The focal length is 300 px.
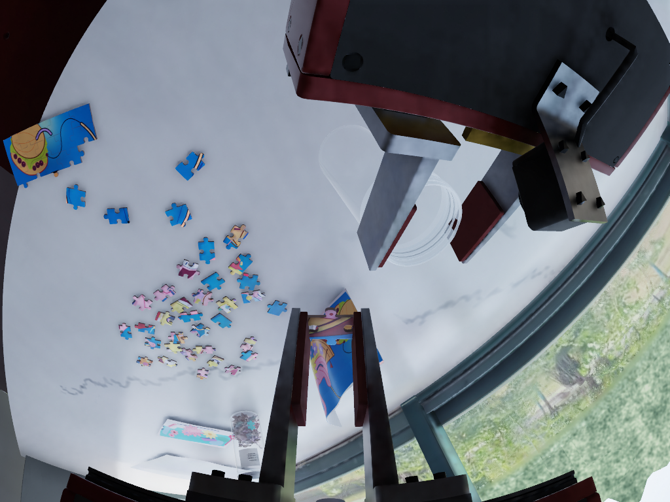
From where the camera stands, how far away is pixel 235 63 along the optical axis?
18.0 cm

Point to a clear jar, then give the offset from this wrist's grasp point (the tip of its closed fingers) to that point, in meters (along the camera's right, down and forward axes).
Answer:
[239,423], offset (-0.155, 0.250, 0.299)

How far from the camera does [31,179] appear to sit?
16.2 cm

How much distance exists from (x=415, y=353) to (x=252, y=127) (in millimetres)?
430

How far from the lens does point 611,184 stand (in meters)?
0.401

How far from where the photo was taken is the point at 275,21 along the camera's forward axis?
0.556 ft

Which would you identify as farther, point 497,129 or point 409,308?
point 409,308

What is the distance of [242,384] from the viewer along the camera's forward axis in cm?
40.1

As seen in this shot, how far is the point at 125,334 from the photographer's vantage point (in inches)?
11.27

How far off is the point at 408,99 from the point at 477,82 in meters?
0.019

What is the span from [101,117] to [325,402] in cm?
35.1

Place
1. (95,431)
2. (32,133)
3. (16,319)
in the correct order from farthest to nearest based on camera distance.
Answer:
1. (95,431)
2. (16,319)
3. (32,133)

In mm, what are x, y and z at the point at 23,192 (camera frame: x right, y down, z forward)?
(-278, -52, 166)

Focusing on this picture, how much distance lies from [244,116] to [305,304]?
210mm

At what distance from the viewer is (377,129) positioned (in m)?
0.081

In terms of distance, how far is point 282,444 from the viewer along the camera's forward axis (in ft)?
0.252

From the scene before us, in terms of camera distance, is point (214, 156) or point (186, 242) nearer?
point (214, 156)

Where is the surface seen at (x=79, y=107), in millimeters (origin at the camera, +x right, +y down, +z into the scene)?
(-192, -108, 153)
